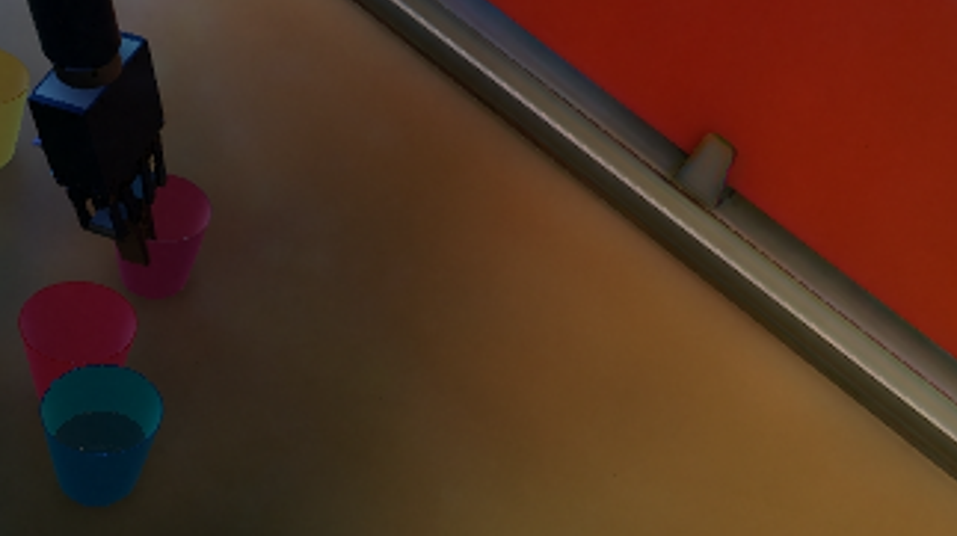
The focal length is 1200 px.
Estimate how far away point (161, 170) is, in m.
0.903
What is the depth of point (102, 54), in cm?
76.1
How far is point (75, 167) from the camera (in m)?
0.810
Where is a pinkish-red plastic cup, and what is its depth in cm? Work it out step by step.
Pixel: (66, 318)
Edge pixels: (23, 350), (132, 307)
Size in the image = √((132 - 23)² + (350 - 307)²) = 117 px
True size ≈ 8.1 cm
Distance from the camera = focal length × true size / size in the image = 1200 × 8.1 / 117 = 83.1 cm
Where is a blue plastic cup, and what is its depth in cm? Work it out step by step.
Pixel: (108, 430)
Edge pixels: (100, 364), (100, 505)
Size in the image = 505 - 364 = 141 px
True size ≈ 10.0 cm
Distance from the camera = focal length × true size / size in the image = 1200 × 10.0 / 141 = 85.1 cm
